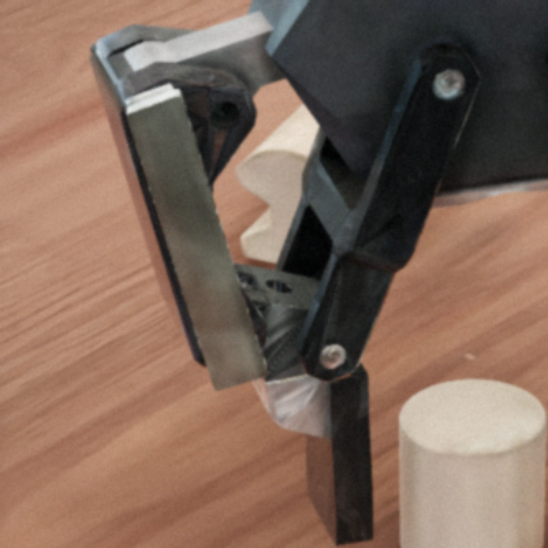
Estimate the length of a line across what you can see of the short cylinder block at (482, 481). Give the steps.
True span ~ 2.9 cm
Edges: (399, 481), (545, 481)
Span in the image = 545 - 399 = 146 px
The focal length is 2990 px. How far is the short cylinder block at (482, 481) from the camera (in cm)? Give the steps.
Distance = focal length * true span / span in the image = 2990 * 2.9 / 146 = 59.4 cm
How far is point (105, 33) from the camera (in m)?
0.816
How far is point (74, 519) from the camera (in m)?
0.604
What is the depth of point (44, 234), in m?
0.713
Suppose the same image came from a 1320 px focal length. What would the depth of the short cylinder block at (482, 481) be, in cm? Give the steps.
Distance = focal length * true span / span in the image = 1320 * 2.9 / 146 = 26.2 cm
